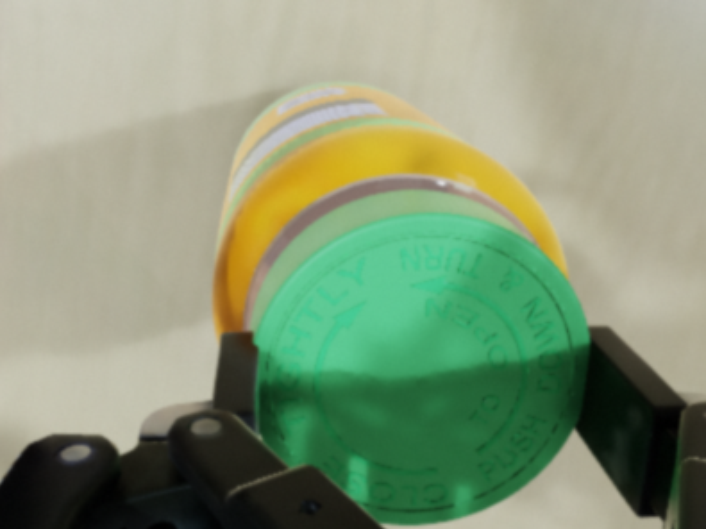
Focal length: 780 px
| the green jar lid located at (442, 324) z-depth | 15.3 cm |
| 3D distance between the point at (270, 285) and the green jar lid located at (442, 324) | 3.5 cm |
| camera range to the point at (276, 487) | 9.5 cm |
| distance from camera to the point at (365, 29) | 32.4 cm |
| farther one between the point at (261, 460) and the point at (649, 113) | the point at (649, 113) |
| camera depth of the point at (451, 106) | 33.7 cm |
